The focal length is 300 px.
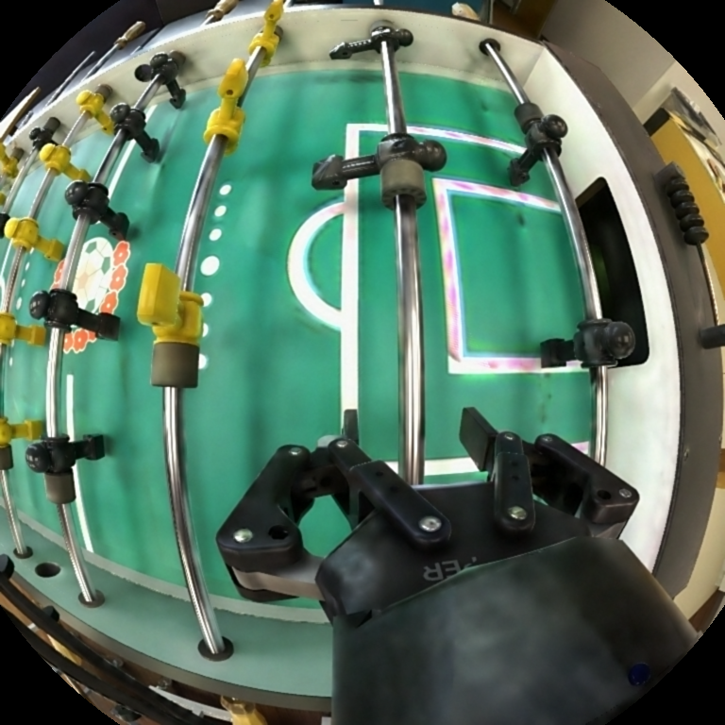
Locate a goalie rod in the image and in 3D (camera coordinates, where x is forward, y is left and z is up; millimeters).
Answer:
(598, 333), at (164, -165, 20)

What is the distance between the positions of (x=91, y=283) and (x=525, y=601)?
433 mm

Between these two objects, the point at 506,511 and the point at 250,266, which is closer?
the point at 506,511

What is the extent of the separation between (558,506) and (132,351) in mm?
355

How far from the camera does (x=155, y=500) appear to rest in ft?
0.749

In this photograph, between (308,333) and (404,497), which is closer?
(404,497)

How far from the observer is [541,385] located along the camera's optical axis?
251 mm

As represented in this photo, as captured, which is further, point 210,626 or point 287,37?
point 287,37

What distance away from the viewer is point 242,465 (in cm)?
23.6

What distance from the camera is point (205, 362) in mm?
244

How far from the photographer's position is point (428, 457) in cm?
24.2

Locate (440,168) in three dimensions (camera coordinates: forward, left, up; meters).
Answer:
(0.183, -0.057, 0.142)

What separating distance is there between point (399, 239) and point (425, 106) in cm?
28.4

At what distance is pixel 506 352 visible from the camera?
0.253 metres

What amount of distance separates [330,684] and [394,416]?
0.751 ft

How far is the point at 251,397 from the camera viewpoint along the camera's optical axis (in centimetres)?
24.3

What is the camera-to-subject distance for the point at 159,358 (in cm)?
15.3

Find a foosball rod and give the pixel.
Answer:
(90, 210)

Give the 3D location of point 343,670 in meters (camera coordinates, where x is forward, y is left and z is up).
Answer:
(0.034, 0.004, -0.056)
